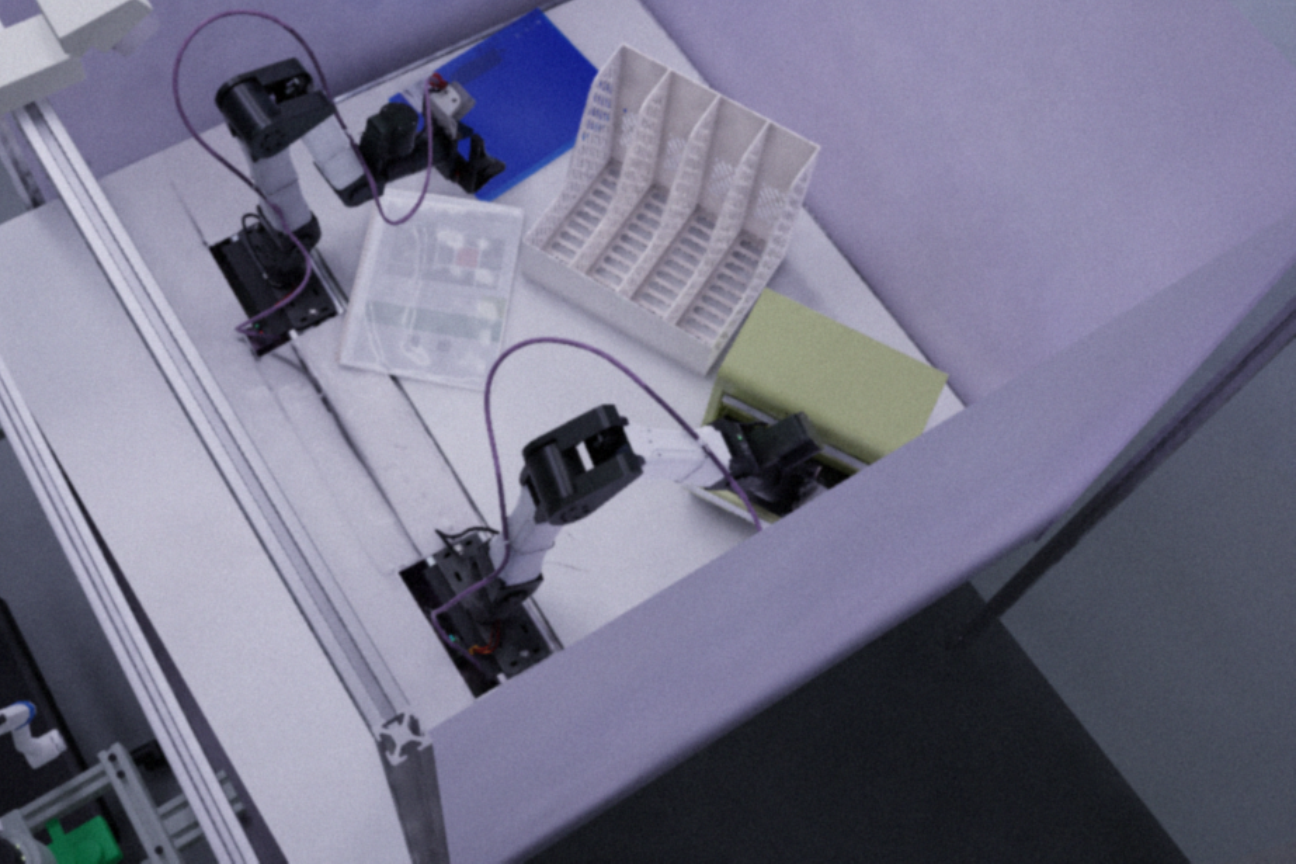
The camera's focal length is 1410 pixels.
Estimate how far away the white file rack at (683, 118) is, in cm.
207.4
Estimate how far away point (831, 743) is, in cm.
266.1
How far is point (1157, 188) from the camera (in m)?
1.576
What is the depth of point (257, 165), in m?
1.859
